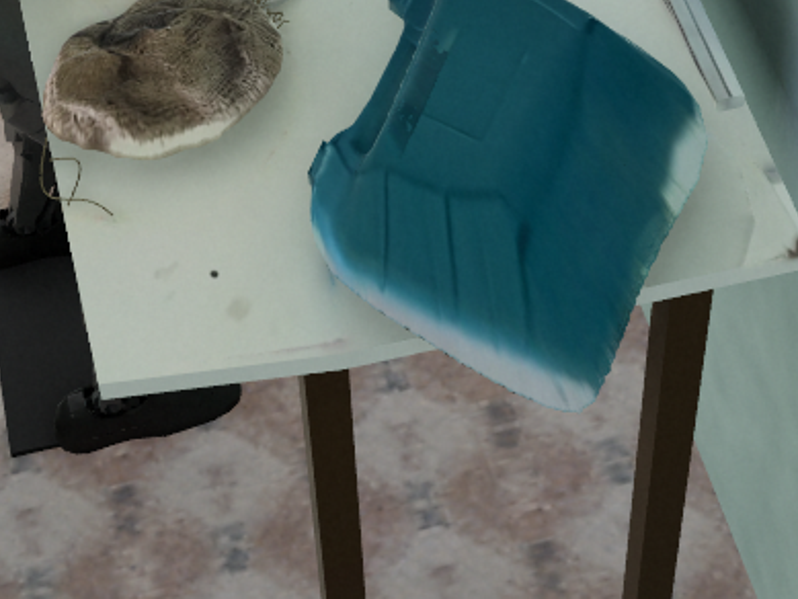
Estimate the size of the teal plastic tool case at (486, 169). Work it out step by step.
Actual size ≈ 23.8 cm
Opposite edges: (361, 111), (660, 249)
Size in pixels = √((660 - 361)² + (249 - 111)²) = 329 px
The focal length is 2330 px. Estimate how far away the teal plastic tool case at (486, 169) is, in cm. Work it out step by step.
Distance from the camera = focal length × actual size / size in pixels = 2330 × 23.8 / 329 = 168.6 cm
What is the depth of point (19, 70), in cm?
201.5
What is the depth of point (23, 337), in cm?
257.3
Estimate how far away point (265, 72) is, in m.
1.745
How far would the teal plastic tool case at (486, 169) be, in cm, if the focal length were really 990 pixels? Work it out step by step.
Distance from the camera = focal length × actual size / size in pixels = 990 × 23.8 / 329 = 71.6 cm
